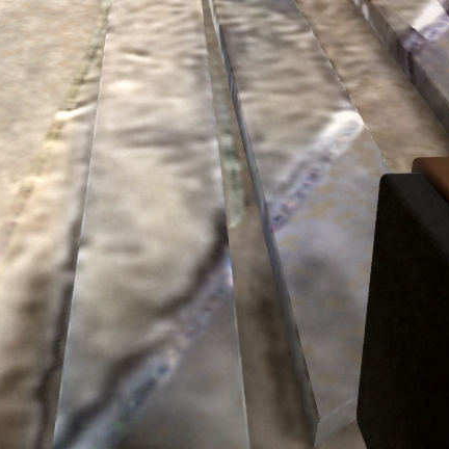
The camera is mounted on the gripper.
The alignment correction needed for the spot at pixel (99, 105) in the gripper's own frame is 1 centimetre to the left and 1 centimetre down.
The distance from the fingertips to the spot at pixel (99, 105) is 11 centimetres.
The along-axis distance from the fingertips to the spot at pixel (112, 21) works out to 15 centimetres.
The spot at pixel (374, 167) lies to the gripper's right.
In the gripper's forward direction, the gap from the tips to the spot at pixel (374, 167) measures 8 centimetres.
